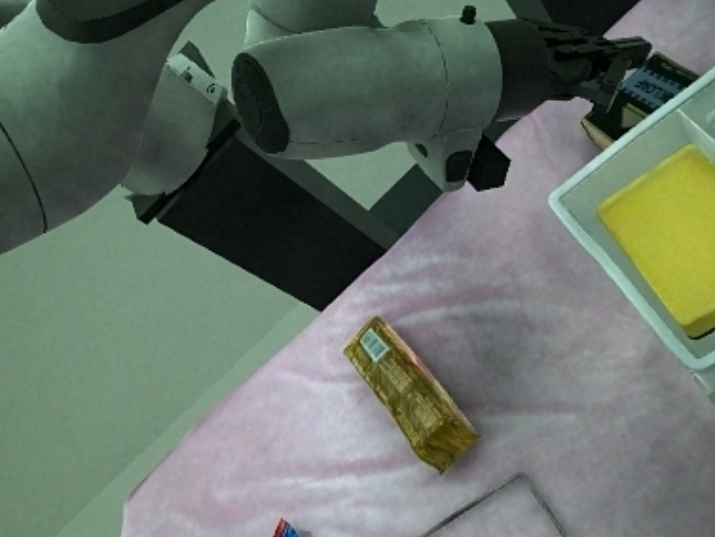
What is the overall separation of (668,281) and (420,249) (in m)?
0.424

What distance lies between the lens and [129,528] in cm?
89.9

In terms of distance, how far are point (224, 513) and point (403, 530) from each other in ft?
0.807

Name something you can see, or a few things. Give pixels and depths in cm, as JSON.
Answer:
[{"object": "gold biscuit packet", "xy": [391, 376], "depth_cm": 69.6}, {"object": "yellow sponge", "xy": [706, 245], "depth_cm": 38.7}]

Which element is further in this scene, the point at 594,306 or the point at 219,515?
the point at 219,515

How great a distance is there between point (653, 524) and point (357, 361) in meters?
0.307

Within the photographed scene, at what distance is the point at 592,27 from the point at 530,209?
33.0 cm

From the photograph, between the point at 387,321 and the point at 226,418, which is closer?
the point at 387,321

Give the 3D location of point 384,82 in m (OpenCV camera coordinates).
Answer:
(0.017, -0.123, 0.465)

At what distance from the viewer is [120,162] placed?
420 mm

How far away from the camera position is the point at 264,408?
2.771 ft

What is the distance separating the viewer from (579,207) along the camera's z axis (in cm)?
45.1

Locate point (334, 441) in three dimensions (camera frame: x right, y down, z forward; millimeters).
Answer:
(-25, 190, 767)

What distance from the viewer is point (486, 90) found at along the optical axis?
501 mm

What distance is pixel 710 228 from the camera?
38.9 cm

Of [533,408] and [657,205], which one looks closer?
[657,205]

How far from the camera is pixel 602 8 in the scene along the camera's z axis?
0.904 metres

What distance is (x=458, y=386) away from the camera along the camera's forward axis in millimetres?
707
